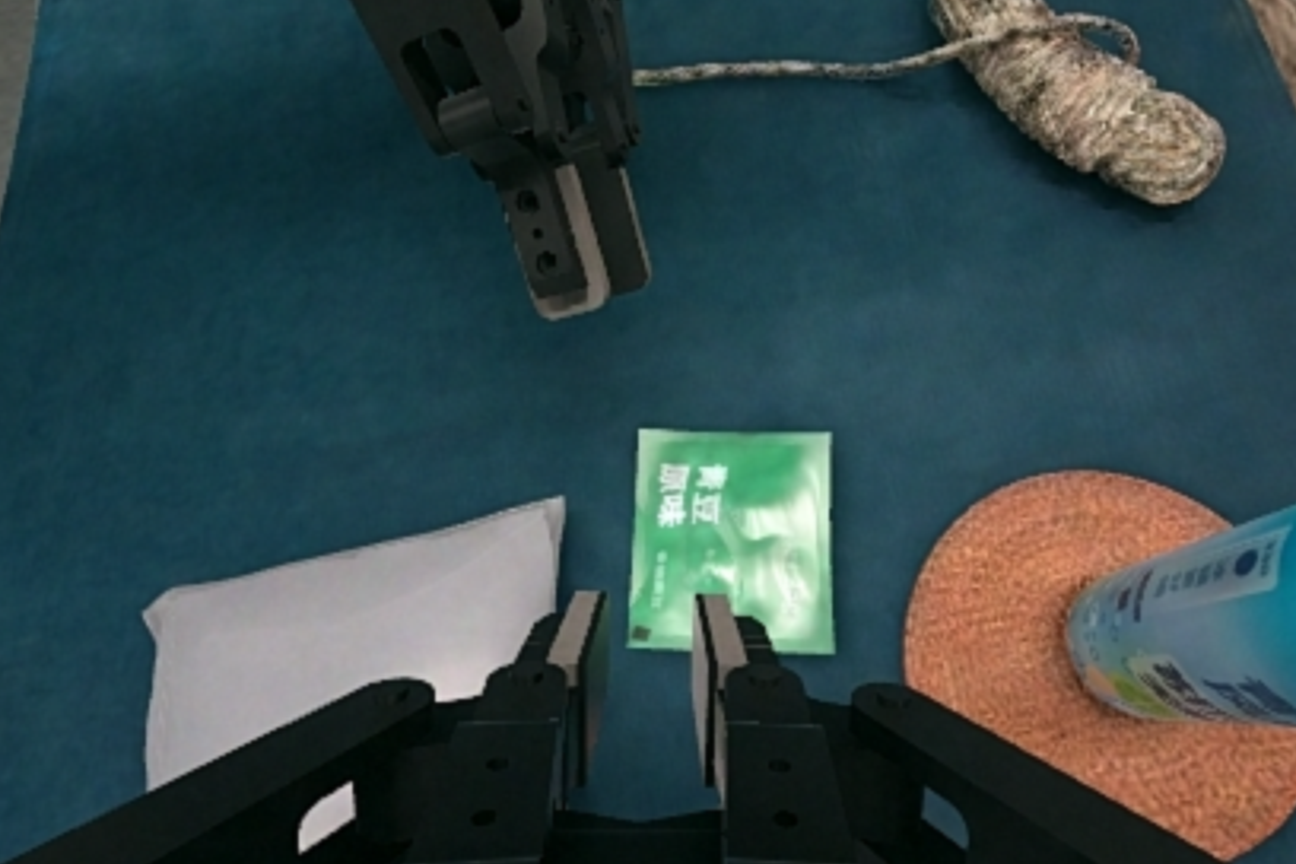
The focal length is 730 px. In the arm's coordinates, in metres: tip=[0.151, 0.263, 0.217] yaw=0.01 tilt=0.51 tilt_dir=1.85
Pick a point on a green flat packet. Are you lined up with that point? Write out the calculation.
Green flat packet: at (713, 522)
Where the gripper would land: (711, 673)
Gap right in the image ≈ 0.002 m
Gap up in the image ≈ 0.064 m
Image right, in the arm's axes = (cos(yaw), sin(yaw)) = (cos(0.01), sin(0.01)) = (1.000, 0.010)
Image up, in the arm's axes = (-sin(yaw), cos(yaw)) = (-0.010, 1.000)
Move = gap right · image right + gap up · image up = 0.002 · (1.000, 0.010) + 0.064 · (-0.010, 1.000) = (0.001, 0.064) m
Goal = tip + move = (0.151, 0.263) + (0.001, 0.064) = (0.152, 0.327) m
Length of the move = √(0.001² + 0.064²) = 0.064 m
Lined up (within 0.02 m)? 0.064 ≥ 0.02, so no
